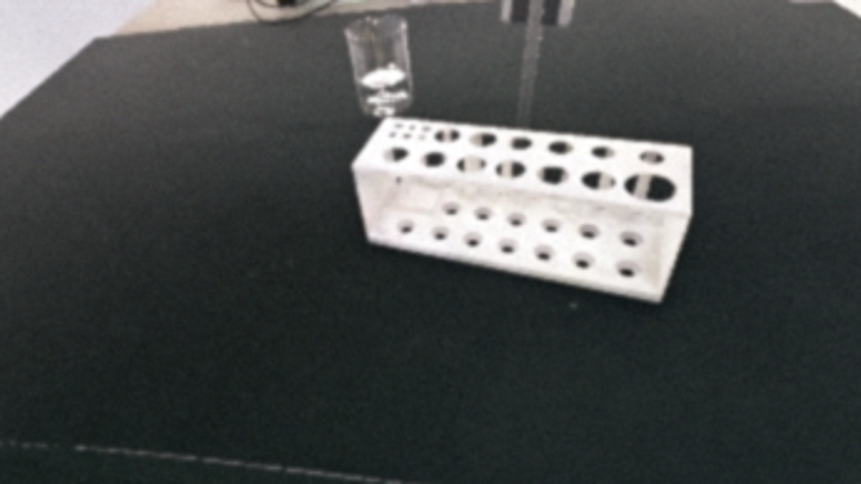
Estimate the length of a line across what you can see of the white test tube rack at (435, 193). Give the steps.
Real span: about 24.0 cm
Edges: (359, 192), (685, 225)
Span in pixels = sqrt((685 - 359)^2 + (225 - 192)^2) = 328 px
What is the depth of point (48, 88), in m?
0.85
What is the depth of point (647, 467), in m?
0.28
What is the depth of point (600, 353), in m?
0.34
